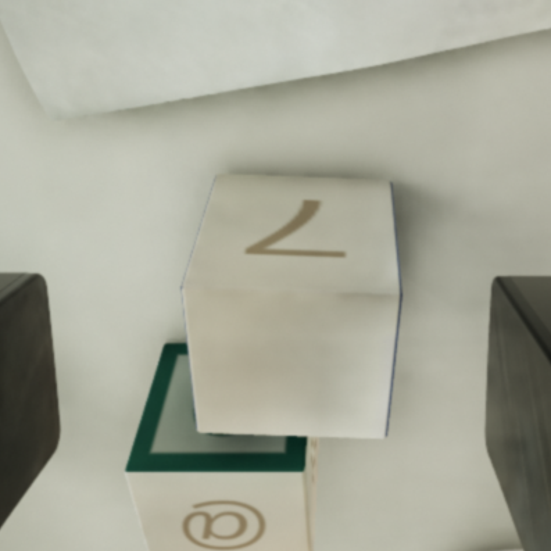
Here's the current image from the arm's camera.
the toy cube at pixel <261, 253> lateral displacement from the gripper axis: 0.4 centimetres left.
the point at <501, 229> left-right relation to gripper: Right.
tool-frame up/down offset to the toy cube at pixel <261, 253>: 0.5 centimetres up.
